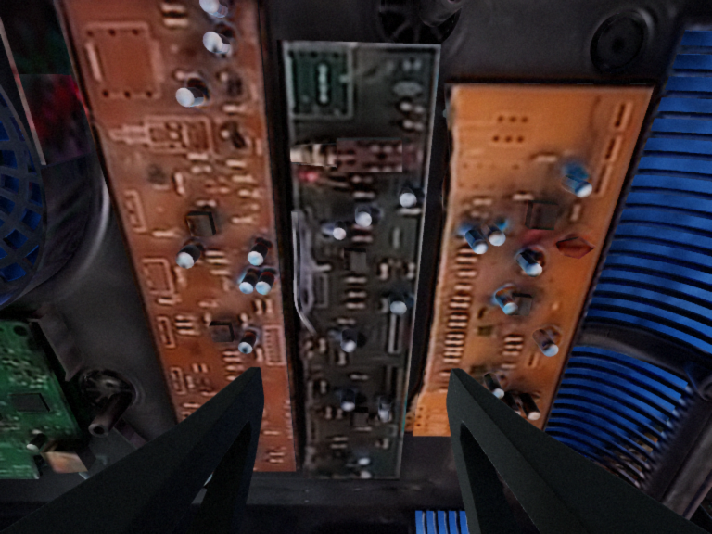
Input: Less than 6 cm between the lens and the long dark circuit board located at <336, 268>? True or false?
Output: false
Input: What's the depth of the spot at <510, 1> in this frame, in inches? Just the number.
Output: 4.4
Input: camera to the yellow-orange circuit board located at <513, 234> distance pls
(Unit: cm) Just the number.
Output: 14.0
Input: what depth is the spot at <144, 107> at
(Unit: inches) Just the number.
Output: 4.8
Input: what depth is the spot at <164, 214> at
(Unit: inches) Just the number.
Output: 5.4
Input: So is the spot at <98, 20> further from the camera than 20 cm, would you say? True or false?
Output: false
